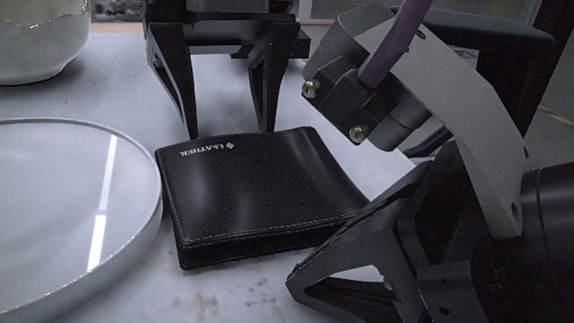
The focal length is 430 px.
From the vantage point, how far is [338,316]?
184mm

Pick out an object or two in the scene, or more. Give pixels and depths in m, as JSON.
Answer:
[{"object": "black leather wallet", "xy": [297, 174], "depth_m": 0.264}]

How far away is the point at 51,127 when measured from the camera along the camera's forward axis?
0.286 metres

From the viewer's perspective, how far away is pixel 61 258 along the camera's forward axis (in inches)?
7.59

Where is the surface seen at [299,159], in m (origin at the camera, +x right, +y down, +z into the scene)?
(0.008, -0.001, 0.279)

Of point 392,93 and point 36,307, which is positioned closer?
point 392,93

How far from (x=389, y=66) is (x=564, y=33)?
1.558 metres

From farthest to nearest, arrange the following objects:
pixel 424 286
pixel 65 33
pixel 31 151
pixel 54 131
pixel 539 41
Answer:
pixel 539 41, pixel 65 33, pixel 54 131, pixel 31 151, pixel 424 286

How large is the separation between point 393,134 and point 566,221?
5.1 centimetres

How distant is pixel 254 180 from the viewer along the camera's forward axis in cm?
25.0

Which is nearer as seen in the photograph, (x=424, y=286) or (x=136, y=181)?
(x=424, y=286)

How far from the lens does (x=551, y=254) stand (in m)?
0.114

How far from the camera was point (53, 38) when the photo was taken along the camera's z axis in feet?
1.105

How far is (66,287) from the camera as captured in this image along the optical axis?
0.177m

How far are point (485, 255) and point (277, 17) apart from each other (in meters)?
0.231

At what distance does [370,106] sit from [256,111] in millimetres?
222

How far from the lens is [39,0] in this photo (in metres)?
0.416

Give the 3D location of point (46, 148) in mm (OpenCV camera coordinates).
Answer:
(-148, -8, 264)
